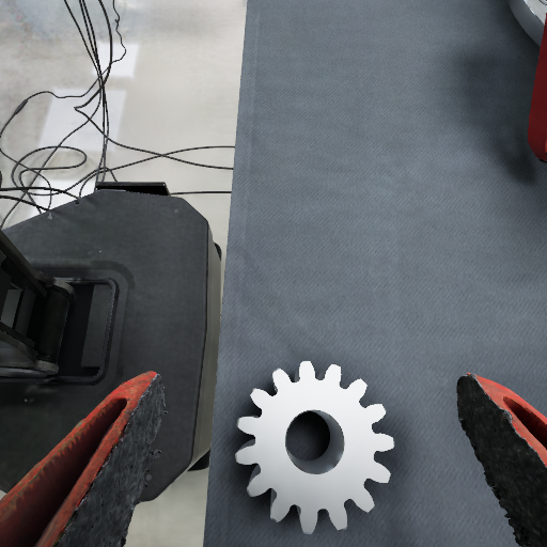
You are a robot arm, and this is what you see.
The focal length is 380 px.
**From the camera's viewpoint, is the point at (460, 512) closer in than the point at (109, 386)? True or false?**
True.

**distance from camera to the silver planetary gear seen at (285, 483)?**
9.8 cm, roughly.

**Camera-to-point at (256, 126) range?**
The depth is 16.6 cm.

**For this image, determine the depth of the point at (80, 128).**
It's 126.1 cm away.

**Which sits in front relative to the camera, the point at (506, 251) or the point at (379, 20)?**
The point at (506, 251), by the look of it.

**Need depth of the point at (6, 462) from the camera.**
About 64.1 cm.

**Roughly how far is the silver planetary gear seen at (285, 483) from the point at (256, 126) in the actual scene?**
13.6 cm

